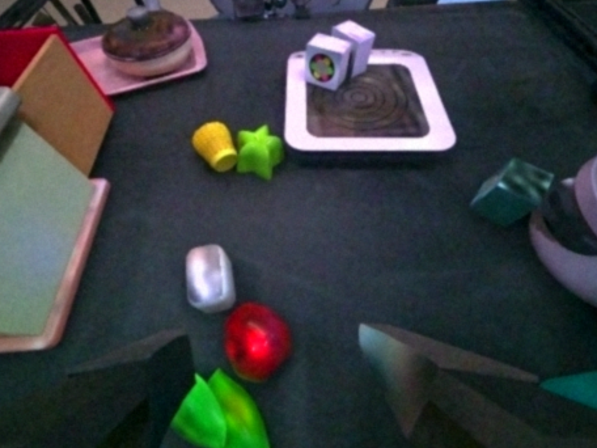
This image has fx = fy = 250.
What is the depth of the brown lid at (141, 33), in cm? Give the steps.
Real span ≈ 11.1 cm
Opposite edges: (105, 33), (191, 33)
Span in the image = 191 - 105 = 86 px
Distance from the camera = focal length × real span / span in the image = 250 × 11.1 / 86 = 32.3 cm
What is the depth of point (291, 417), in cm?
16.0
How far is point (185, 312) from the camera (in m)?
0.194
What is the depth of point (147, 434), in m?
0.063
